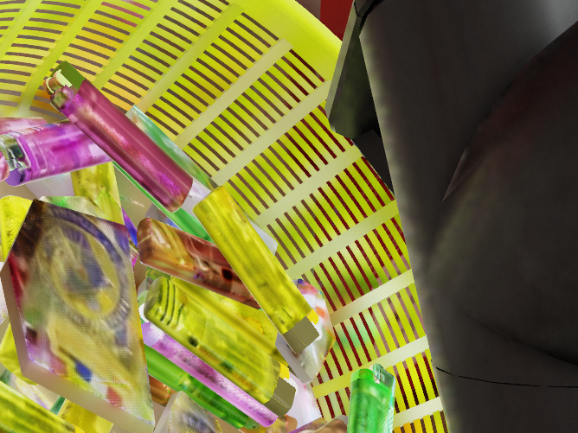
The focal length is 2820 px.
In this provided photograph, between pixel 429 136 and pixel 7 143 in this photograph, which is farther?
pixel 7 143

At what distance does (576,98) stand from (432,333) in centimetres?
7.9

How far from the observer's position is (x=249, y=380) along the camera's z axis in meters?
1.15

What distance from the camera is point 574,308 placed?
1.777 feet

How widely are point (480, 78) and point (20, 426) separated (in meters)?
0.50

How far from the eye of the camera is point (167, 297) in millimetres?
1136

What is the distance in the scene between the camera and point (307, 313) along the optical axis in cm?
119.6

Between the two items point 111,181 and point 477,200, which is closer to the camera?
point 477,200

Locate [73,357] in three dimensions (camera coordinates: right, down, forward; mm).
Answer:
(-84, 55, 1091)

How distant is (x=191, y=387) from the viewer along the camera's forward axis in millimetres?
1157

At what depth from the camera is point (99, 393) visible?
1.09 m

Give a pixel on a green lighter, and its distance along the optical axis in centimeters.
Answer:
[369,429], 117.7 centimeters

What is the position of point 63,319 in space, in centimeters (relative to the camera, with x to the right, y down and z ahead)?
(-8.8, 4.0, 109.7)

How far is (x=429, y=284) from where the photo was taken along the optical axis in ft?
1.93

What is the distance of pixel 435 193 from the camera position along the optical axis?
0.58 metres

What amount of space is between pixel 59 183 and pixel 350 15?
56.2cm

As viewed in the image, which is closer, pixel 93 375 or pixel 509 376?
pixel 509 376

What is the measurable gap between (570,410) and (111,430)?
0.60 m
